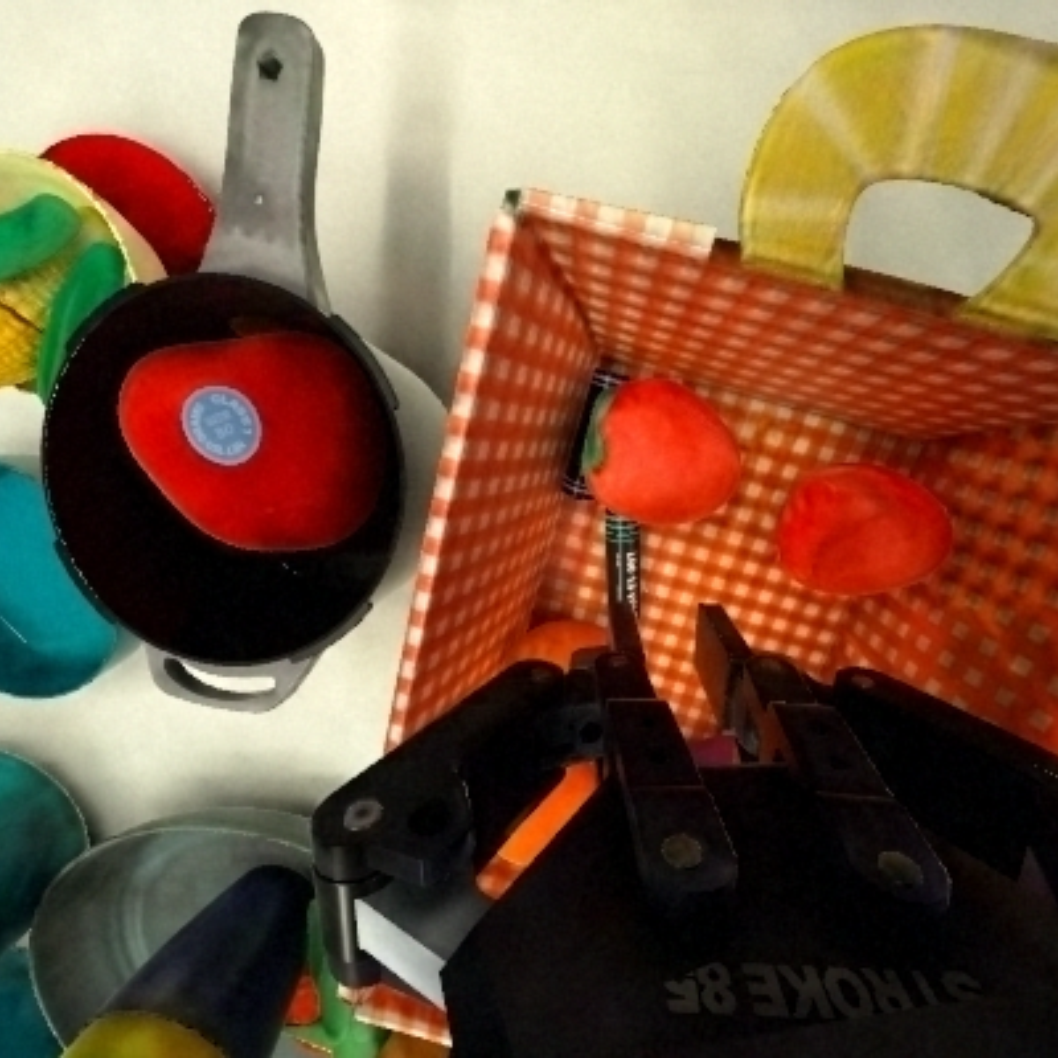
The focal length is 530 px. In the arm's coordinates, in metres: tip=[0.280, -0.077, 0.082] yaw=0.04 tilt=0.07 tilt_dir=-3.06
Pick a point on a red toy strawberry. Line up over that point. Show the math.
Red toy strawberry: at (667, 429)
Where the gripper would land: (649, 568)
Gap right in the picture ≈ -0.001 m
Gap up in the picture ≈ 0.062 m
Picture right, in the arm's axes = (cos(yaw), sin(yaw)) = (cos(0.04), sin(0.04)) = (0.999, 0.040)
Picture up, in the arm's axes = (-sin(yaw), cos(yaw)) = (-0.040, 0.999)
Move = gap right × picture right + gap up × picture up = -0.001 × (0.999, 0.040) + 0.062 × (-0.040, 0.999) = (-0.003, 0.062) m
New position = tip + move = (0.280, -0.077) + (-0.003, 0.062) = (0.277, -0.015) m
Distance to move = √((-0.003)² + 0.062²) = 0.062 m
Already lined up (within 0.02 m)? 0.062 ≥ 0.02, so no
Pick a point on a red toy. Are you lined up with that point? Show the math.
Red toy: at (244, 424)
Where the gripper would land: (649, 568)
Gap right in the picture ≈ -0.129 m
Gap up in the picture ≈ 0.063 m
Picture right, in the arm's axes = (cos(yaw), sin(yaw)) = (cos(0.04), sin(0.04)) = (0.999, 0.040)
Picture up, in the arm's axes = (-sin(yaw), cos(yaw)) = (-0.040, 0.999)
Move = gap right × picture right + gap up × picture up = -0.129 × (0.999, 0.040) + 0.063 × (-0.040, 0.999) = (-0.131, 0.058) m
New position = tip + move = (0.280, -0.077) + (-0.131, 0.058) = (0.149, -0.019) m
Distance to move = √((-0.131)² + 0.058²) = 0.143 m
Lined up (within 0.02 m)? 0.143 ≥ 0.02, so no
